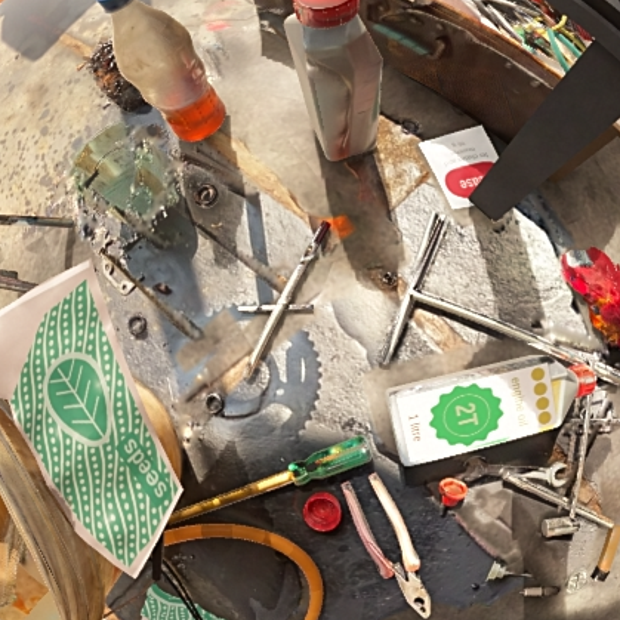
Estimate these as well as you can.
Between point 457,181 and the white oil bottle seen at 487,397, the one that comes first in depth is the white oil bottle seen at 487,397.
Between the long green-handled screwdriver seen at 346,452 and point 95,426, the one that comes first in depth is point 95,426.
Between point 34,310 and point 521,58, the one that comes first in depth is point 34,310.
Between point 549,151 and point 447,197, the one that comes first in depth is point 549,151.
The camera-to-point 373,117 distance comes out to 376 mm.
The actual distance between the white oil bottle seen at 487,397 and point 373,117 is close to 301 mm.
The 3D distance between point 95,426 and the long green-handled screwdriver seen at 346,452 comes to 259 mm.
